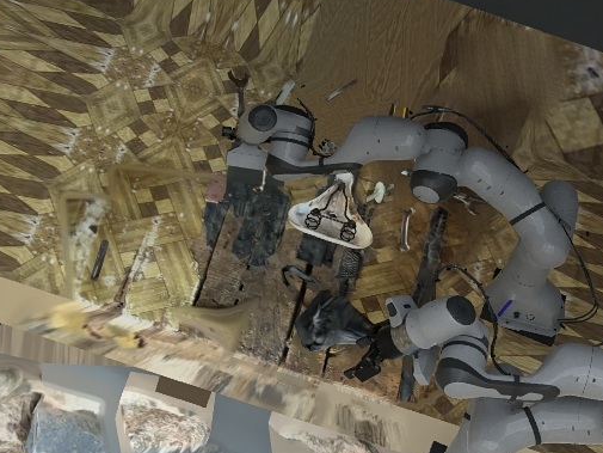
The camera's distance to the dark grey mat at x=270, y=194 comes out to 14.3 feet.
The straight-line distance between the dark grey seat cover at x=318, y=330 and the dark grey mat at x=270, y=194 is 1.5 feet.
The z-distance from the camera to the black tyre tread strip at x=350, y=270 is 14.0 feet.
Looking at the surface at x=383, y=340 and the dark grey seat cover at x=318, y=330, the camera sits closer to the surface at x=383, y=340.
